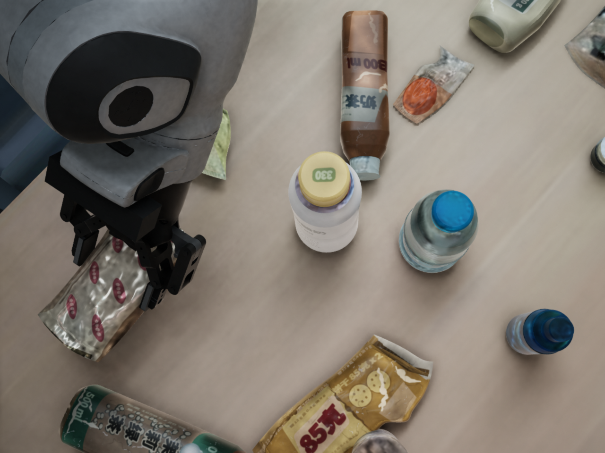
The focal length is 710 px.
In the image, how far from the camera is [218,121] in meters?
0.566

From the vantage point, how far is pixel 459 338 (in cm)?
73.9

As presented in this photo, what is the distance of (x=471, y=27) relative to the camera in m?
0.787

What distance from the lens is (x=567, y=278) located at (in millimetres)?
745

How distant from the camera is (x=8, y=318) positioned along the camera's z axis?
76.9cm

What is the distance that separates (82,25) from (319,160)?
21.7 cm

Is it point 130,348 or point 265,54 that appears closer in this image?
point 130,348

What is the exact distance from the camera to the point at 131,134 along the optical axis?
1.561ft

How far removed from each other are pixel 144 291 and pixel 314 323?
18.6 cm

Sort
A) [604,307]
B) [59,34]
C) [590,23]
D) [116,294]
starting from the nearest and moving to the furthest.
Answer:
[59,34] → [116,294] → [604,307] → [590,23]

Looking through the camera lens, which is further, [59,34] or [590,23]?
[590,23]

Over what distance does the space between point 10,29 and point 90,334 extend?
1.073 feet

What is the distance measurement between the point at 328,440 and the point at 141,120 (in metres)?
0.380

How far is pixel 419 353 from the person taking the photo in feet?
2.423

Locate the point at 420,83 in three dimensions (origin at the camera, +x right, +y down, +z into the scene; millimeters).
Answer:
(131, -159, 786)

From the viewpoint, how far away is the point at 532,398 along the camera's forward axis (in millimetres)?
724

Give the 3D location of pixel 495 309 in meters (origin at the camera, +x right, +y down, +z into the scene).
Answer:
(0.203, 0.088, 0.743)
